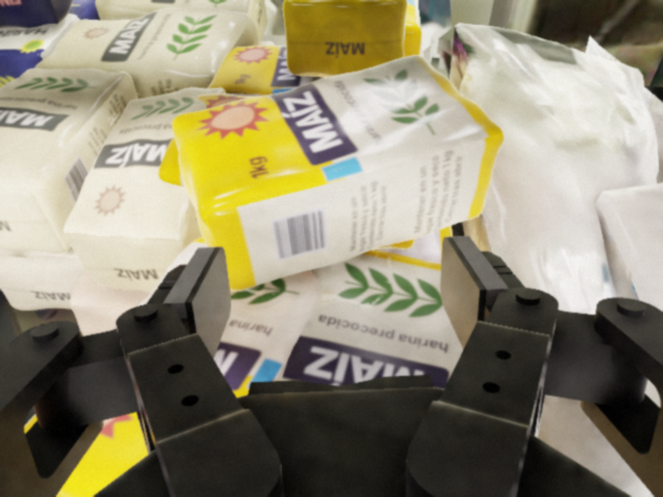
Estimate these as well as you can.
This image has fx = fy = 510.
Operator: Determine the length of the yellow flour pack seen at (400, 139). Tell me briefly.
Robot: 160 millimetres end to end.
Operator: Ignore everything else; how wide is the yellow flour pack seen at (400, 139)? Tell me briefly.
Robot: It measures about 104 millimetres.
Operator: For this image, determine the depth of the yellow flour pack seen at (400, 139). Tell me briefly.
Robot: Close to 265 millimetres.
